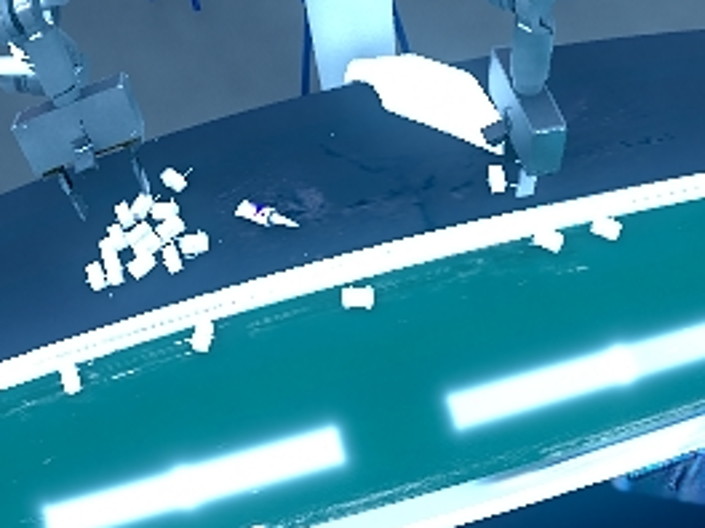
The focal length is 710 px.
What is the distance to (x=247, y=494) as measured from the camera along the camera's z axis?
84.0 centimetres

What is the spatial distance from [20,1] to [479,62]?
752 mm

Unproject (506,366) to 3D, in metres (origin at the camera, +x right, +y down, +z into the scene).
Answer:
(0.197, 0.131, 0.888)

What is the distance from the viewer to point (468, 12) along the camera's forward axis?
2.449m

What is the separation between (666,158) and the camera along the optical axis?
1047 millimetres

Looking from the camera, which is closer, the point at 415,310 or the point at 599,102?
the point at 415,310

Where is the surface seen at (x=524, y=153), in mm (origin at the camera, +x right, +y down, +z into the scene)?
(210, -141, 861)

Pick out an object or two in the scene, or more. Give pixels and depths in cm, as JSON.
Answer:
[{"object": "white belt rail", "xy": [375, 265], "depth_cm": 99.2}, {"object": "flat white sheet", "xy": [452, 113], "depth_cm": 113.4}, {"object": "green conveyor belt", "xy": [89, 473], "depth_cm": 88.3}]

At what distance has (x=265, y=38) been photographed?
8.153 ft

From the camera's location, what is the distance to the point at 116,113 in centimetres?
90.9

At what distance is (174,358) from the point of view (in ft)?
3.140

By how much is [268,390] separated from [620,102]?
29.08 inches

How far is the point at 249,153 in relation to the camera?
3.747 ft

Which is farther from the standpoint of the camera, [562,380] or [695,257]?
[695,257]

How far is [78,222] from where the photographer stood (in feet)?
3.668

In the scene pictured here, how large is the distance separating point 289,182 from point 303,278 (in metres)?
0.180

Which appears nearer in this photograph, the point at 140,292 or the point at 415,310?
the point at 415,310

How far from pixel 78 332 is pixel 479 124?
69.2 centimetres
